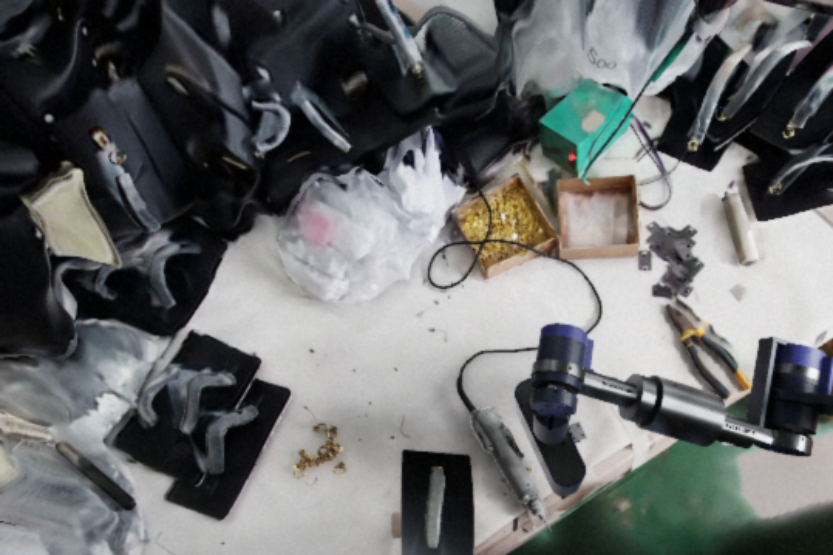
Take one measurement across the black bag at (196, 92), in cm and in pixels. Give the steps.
Real size ≈ 17.2 cm
Endpoints: (157, 110), (244, 72)
Size in pixels = √((244 − 157)² + (110 − 72)²) = 95 px
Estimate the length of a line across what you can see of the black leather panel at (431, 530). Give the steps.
Real size ≈ 12.7 cm
Endpoints: (391, 530), (474, 530)
Size in pixels = 474 − 391 = 83 px
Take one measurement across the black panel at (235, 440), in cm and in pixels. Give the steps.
Real size ≈ 23.2 cm
Endpoints: (194, 509), (270, 383)
Size in pixels = √((270 − 194)² + (509 − 383)²) = 147 px
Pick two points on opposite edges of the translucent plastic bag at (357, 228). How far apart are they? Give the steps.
Real size ≈ 34.3 cm
Endpoints: (284, 266), (454, 178)
Size in pixels = √((454 − 284)² + (266 − 178)²) = 191 px
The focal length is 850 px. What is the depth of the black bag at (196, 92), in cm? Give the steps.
Depth = focal length × real size / size in pixels = 850 × 17.2 / 95 = 153.9 cm
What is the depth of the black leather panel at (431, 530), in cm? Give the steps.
Depth = focal length × real size / size in pixels = 850 × 12.7 / 83 = 130.1 cm
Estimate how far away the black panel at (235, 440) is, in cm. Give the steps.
Depth = focal length × real size / size in pixels = 850 × 23.2 / 147 = 134.1 cm
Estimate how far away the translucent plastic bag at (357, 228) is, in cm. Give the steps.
Depth = focal length × real size / size in pixels = 850 × 34.3 / 191 = 152.6 cm
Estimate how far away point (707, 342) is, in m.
1.426
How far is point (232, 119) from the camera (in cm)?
144.8
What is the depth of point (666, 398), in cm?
106.5
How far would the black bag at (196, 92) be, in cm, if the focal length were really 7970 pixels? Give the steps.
Depth = focal length × real size / size in pixels = 7970 × 17.2 / 95 = 1443.0 cm
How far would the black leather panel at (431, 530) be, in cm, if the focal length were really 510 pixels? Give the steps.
Depth = focal length × real size / size in pixels = 510 × 12.7 / 83 = 78.0 cm
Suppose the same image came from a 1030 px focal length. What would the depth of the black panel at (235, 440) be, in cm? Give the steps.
Depth = focal length × real size / size in pixels = 1030 × 23.2 / 147 = 162.6 cm
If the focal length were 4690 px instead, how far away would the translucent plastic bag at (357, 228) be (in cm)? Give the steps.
Depth = focal length × real size / size in pixels = 4690 × 34.3 / 191 = 842.2 cm
